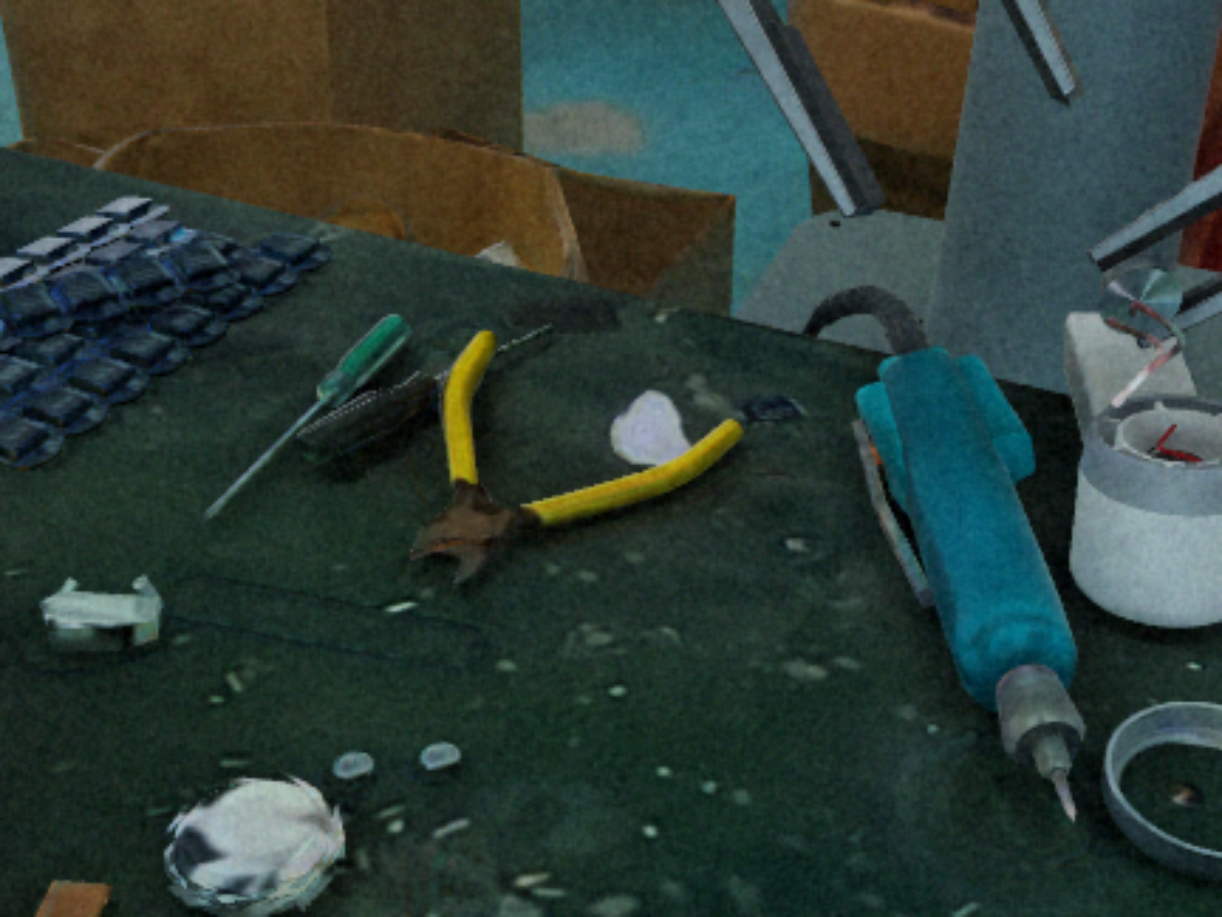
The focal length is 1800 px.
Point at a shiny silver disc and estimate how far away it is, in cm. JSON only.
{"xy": [289, 844], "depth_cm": 44.9}
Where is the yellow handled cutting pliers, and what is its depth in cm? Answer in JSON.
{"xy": [465, 522], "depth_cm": 56.7}
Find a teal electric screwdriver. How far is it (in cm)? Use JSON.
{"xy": [1005, 615], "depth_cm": 50.2}
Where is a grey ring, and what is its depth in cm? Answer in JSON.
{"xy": [1124, 745], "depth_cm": 50.4}
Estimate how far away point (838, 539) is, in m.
0.583
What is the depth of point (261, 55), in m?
1.757
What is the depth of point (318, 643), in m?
0.530
